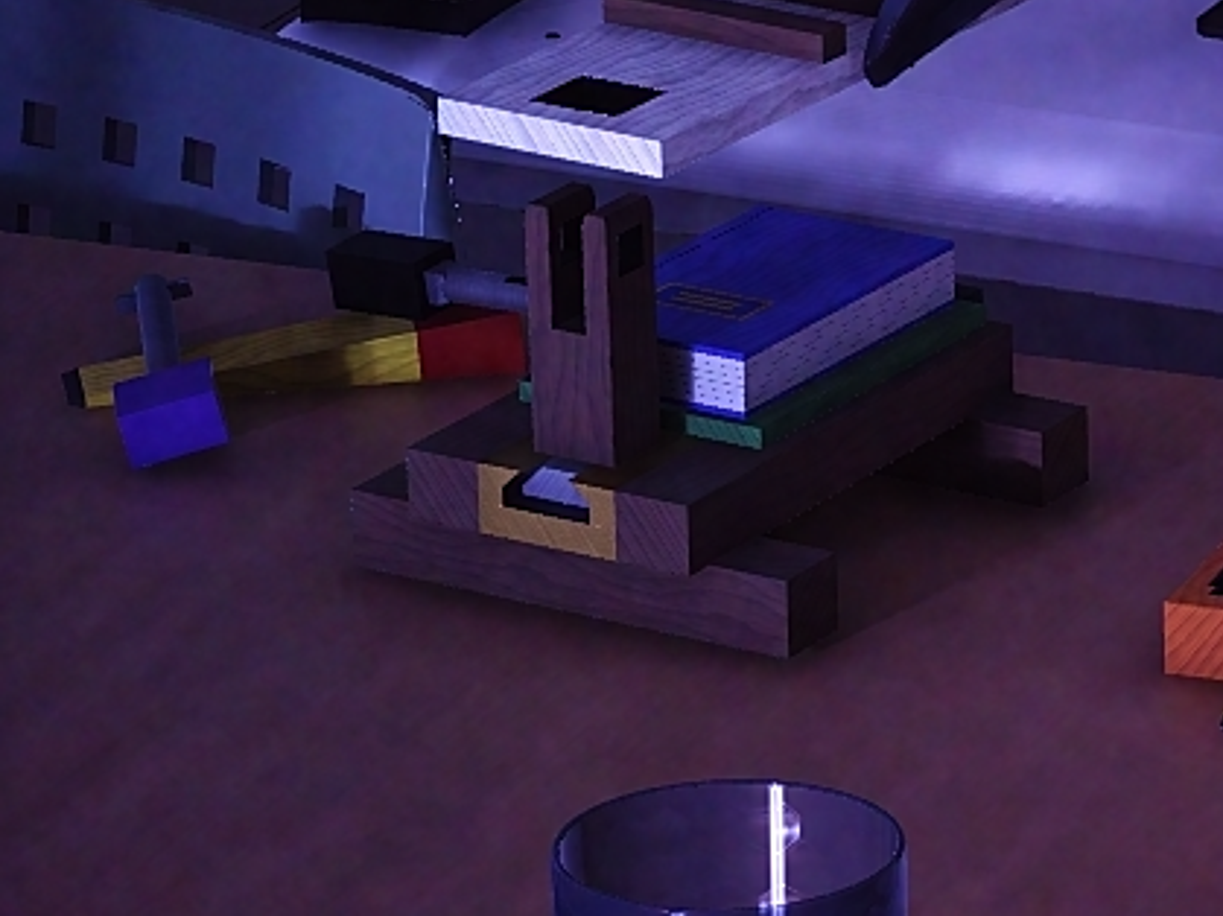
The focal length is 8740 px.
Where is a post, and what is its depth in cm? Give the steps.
Pixel: (596, 398)
Endpoints: (591, 466), (593, 192)
Apparent size = √((593 − 591)² + (466 − 192)²) = 274 px
Real size ≈ 7.2 cm
Distance from the camera = focal length × real size ÷ apparent size = 8740 × 7.2 ÷ 274 = 229.7 cm
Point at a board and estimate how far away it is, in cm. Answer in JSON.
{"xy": [751, 33], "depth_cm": 231.0}
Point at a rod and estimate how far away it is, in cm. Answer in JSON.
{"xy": [164, 406], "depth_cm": 242.0}
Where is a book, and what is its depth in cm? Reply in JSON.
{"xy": [809, 296], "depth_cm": 235.2}
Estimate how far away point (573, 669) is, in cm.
228.0
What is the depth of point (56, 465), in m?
2.43
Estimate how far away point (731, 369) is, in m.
2.31
